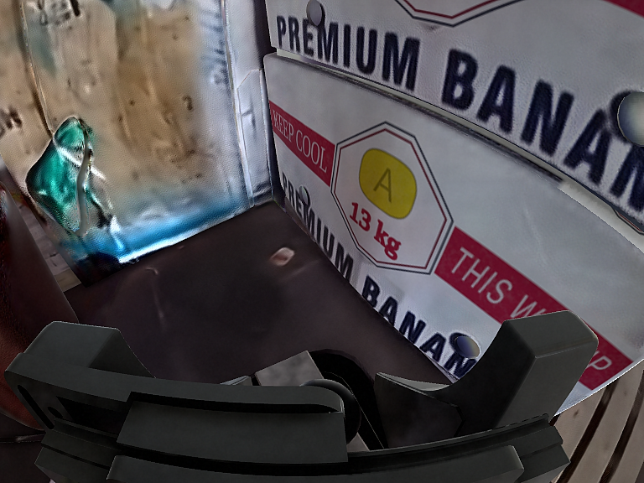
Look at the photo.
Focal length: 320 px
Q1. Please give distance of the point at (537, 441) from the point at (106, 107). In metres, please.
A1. 0.432 metres

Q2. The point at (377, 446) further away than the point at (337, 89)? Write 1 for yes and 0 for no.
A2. 0

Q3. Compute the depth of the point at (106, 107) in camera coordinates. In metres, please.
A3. 0.298 metres

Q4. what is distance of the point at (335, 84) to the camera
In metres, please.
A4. 0.286 metres

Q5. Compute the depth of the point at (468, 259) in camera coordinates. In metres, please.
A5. 0.229 metres

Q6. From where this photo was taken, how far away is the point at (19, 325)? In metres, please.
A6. 0.215 metres

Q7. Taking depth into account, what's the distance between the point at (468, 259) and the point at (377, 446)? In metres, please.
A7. 0.181 metres

